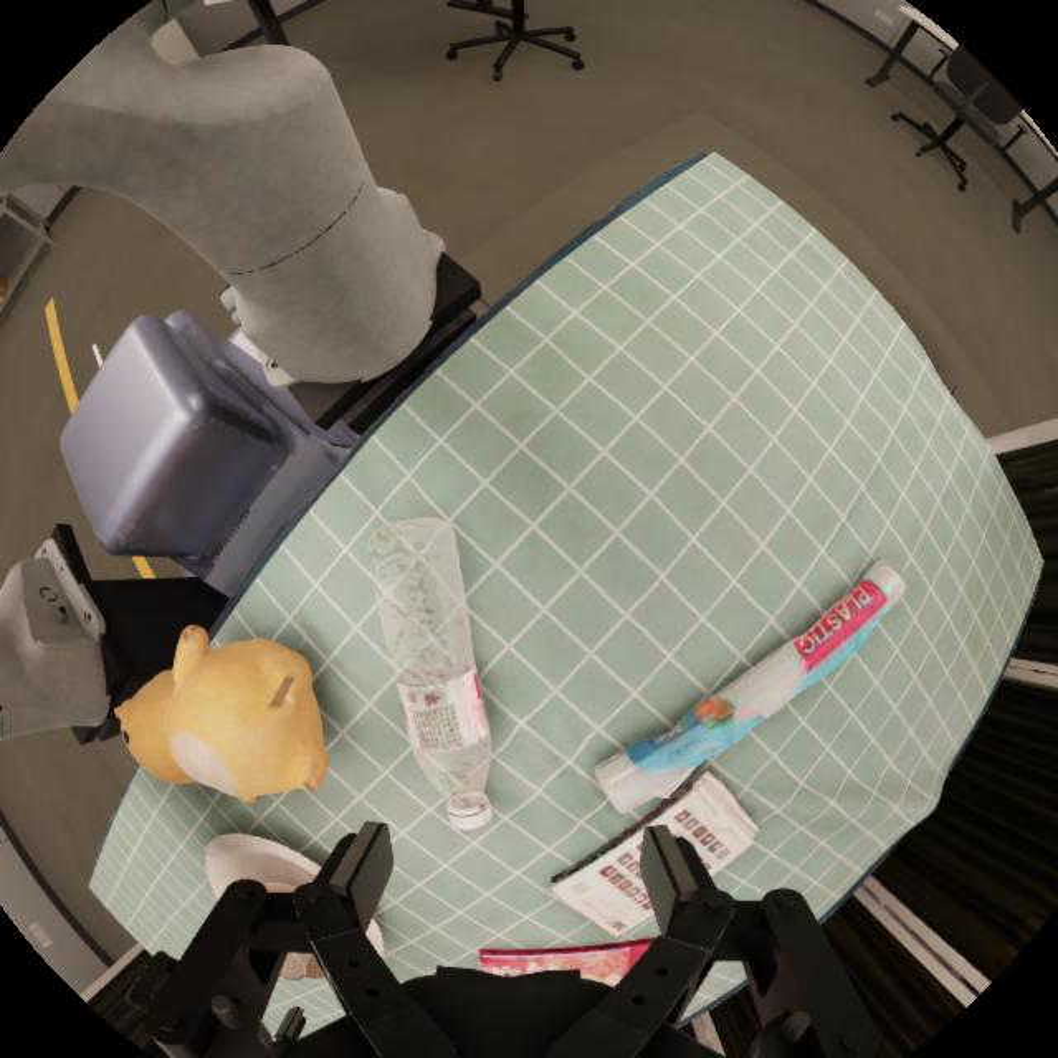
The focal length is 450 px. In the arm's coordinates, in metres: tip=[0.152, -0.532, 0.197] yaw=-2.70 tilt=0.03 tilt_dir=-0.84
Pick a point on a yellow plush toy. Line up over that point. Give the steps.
Yellow plush toy: pixel (190, 716)
Spot straight below the gripper: (525, 690)
Error right in the picture: about -0.212 m
Error up in the picture: about -0.007 m
Picture right, in the arm's axes = (cos(yaw), sin(yaw)) = (cos(-2.70), sin(-2.70)) = (-0.904, -0.427)
Picture up, in the arm's axes = (-sin(yaw), cos(yaw)) = (0.427, -0.904)
Move = error right * picture right + error up * picture up = -0.212 * (-0.904, -0.427) + (-0.007) * (0.427, -0.904) = (0.189, 0.097) m
Goal = tip + move = (0.152, -0.532) + (0.189, 0.097) = (0.341, -0.435) m
Distance to move = sqrt(0.189^2 + 0.097^2) = 0.212 m
Lined up before moving (within 0.02 m)? 0.212 >= 0.02, so no
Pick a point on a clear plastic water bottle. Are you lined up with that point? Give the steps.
Clear plastic water bottle: pixel (453, 764)
Spot straight below the gripper: (525, 690)
Error right in the picture: about -0.046 m
Error up in the picture: about -0.037 m
Picture right, in the arm's axes = (cos(yaw), sin(yaw)) = (cos(-2.70), sin(-2.70)) = (-0.904, -0.427)
Picture up, in the arm's axes = (-sin(yaw), cos(yaw)) = (0.427, -0.904)
Move = error right * picture right + error up * picture up = -0.046 * (-0.904, -0.427) + (-0.037) * (0.427, -0.904) = (0.026, 0.053) m
Goal = tip + move = (0.152, -0.532) + (0.026, 0.053) = (0.178, -0.479) m
Distance to move = sqrt(0.026^2 + 0.053^2) = 0.059 m
Lined up (within 0.02 m)? 0.059 >= 0.02, so no
